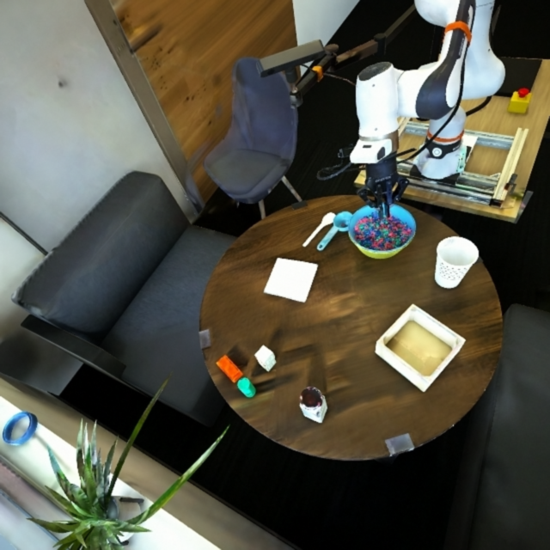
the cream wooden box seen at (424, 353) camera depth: 0.80m
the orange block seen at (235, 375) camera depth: 0.84m
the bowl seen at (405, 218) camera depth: 0.97m
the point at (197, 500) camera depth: 1.29m
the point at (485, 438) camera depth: 1.26m
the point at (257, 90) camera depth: 2.37m
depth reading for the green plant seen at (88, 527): 0.62m
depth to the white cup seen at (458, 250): 0.86m
